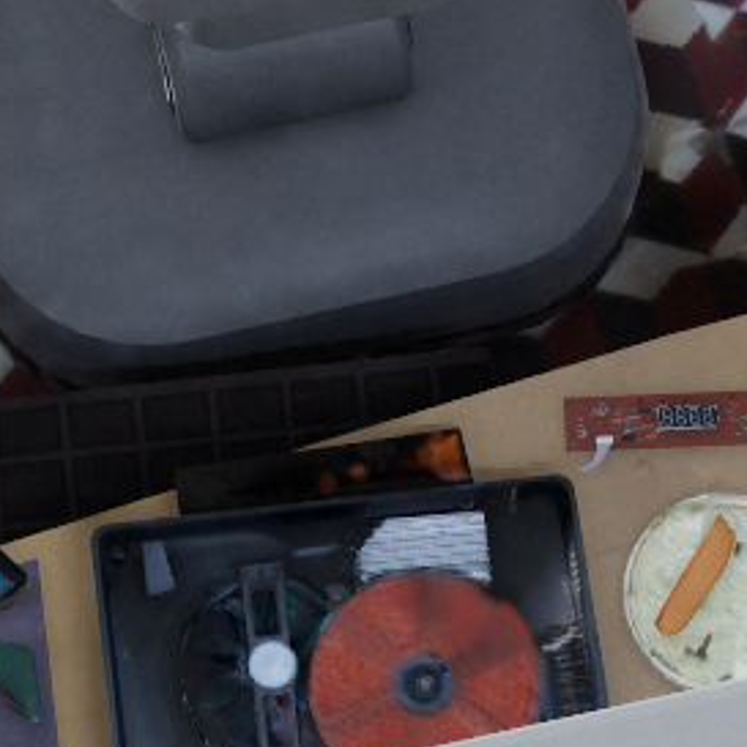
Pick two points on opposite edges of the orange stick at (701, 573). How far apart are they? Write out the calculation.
Actual size ~ 9.2 cm
Edge pixels: (664, 634), (730, 527)
Apparent size = sqrt((730 - 664)**2 + (634 - 527)**2) = 126 px
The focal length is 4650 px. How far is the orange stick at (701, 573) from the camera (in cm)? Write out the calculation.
Depth = focal length * actual size / apparent size = 4650 * 9.2 / 126 = 339.5 cm
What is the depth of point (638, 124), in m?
3.825
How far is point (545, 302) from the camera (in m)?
3.914
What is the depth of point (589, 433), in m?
3.396
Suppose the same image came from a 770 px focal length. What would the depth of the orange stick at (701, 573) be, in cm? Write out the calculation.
Depth = focal length * actual size / apparent size = 770 * 9.2 / 126 = 56.2 cm
